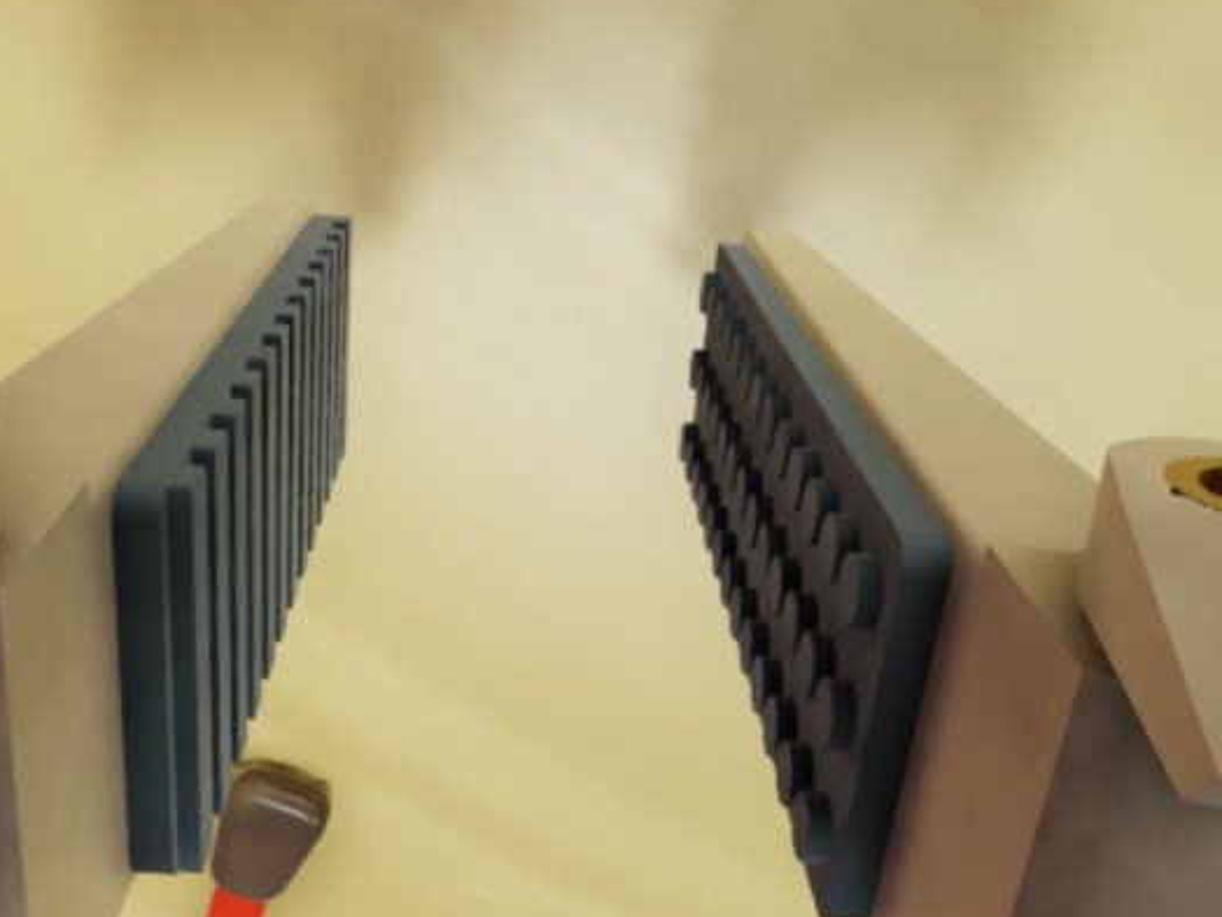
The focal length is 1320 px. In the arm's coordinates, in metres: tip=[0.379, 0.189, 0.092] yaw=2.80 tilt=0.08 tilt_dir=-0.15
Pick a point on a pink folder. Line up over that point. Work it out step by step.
Pink folder: at (243, 862)
Going straight down, the gripper lands at: (548, 237)
Error right in the image: about -0.033 m
Error up in the image: about -0.084 m
Image right, in the arm's axes = (cos(yaw), sin(yaw)) = (cos(2.80), sin(2.80)) = (-0.942, 0.335)
Image up, in the arm's axes = (-sin(yaw), cos(yaw)) = (-0.335, -0.942)
Move = error right * image right + error up * image up = -0.033 * (-0.942, 0.335) + (-0.084) * (-0.335, -0.942) = (0.059, 0.068) m
New position = tip + move = (0.379, 0.189) + (0.059, 0.068) = (0.438, 0.257) m
Distance to move = sqrt(0.059^2 + 0.068^2) = 0.090 m
Lined up before the move (within 0.02 m)? 0.090 >= 0.02, so no
